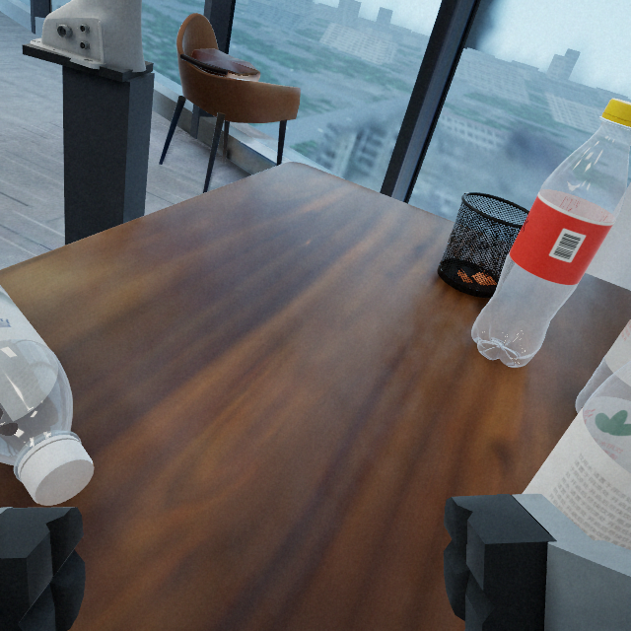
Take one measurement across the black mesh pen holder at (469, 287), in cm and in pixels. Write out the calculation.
Physical size ~ 12.8 cm
Edge pixels: (458, 290), (498, 197)
Size in the image = sqrt((498 - 458)**2 + (290 - 197)**2) = 101 px
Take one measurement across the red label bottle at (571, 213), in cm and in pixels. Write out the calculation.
Physical size ~ 22.3 cm
Edge pixels: (487, 358), (624, 125)
Size in the image = sqrt((624 - 487)**2 + (358 - 125)**2) = 270 px
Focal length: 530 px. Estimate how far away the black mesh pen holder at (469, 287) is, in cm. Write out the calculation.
Distance = focal length * physical size / size in the image = 530 * 12.8 / 101 = 67.2 cm
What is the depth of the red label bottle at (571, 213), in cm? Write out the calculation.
Distance = focal length * physical size / size in the image = 530 * 22.3 / 270 = 43.8 cm
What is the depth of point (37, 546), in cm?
6.8
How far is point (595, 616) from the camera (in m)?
0.063
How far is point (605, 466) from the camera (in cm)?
23.2
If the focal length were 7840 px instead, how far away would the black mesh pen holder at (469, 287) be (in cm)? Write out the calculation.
Distance = focal length * physical size / size in the image = 7840 * 12.8 / 101 = 993.6 cm
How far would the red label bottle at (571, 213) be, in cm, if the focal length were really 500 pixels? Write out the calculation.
Distance = focal length * physical size / size in the image = 500 * 22.3 / 270 = 41.3 cm
